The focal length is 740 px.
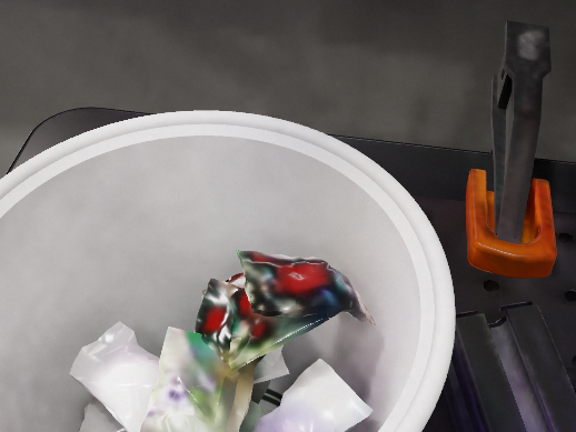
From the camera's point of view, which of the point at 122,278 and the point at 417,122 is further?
the point at 417,122

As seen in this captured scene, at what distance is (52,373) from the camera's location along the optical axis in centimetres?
16.2

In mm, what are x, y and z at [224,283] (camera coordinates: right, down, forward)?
(-13, 14, 147)

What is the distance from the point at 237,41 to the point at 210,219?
0.908 meters

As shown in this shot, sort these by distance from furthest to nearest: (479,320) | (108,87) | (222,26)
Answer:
(108,87) > (222,26) > (479,320)

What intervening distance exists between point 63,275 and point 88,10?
98.7cm

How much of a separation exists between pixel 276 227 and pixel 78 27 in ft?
3.323

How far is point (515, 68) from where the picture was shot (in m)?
0.272

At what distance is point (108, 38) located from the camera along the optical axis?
42.92 inches

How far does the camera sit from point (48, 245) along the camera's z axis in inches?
5.87

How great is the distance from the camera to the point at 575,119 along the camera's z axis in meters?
0.999

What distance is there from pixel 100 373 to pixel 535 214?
16.3cm

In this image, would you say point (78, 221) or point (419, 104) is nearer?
point (78, 221)

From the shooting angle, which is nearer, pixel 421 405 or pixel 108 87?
pixel 421 405

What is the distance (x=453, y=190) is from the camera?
11.51 inches

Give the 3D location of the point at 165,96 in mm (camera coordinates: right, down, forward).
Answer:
(-190, -185, 1144)

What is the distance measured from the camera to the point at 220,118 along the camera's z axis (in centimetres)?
15.1

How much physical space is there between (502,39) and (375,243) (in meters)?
0.867

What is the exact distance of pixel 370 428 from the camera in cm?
15.5

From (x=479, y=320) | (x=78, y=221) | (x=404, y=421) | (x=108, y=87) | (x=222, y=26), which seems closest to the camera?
(x=404, y=421)

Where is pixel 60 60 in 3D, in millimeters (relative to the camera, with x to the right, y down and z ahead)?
(-353, -241, 1144)

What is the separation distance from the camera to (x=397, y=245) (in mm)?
135

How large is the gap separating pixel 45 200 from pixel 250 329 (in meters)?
0.048
